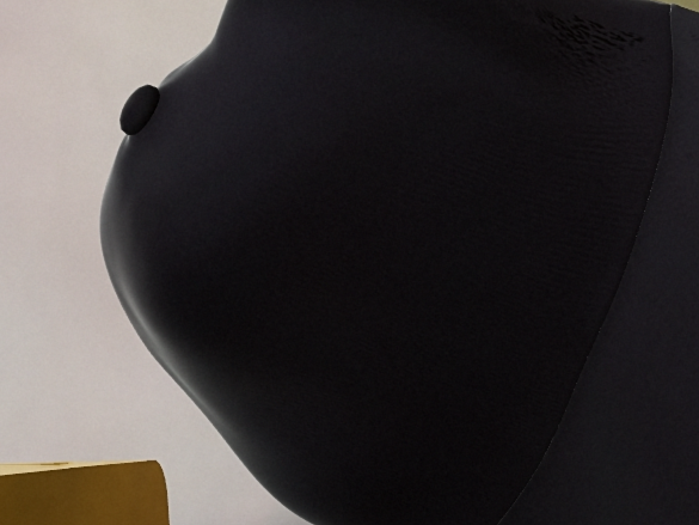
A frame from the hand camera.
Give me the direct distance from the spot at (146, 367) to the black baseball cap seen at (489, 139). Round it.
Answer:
That's roughly 0.37 m.
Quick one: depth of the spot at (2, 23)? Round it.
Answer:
Its depth is about 0.53 m.
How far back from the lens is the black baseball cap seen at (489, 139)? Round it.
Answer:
I'd estimate 0.24 m.
